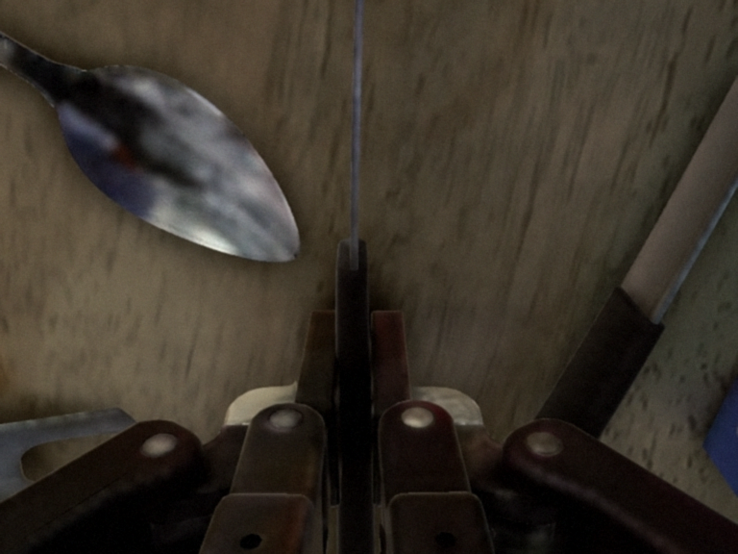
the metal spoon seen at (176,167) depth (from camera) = 14.4 cm
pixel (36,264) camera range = 15.4 cm
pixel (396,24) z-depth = 13.5 cm
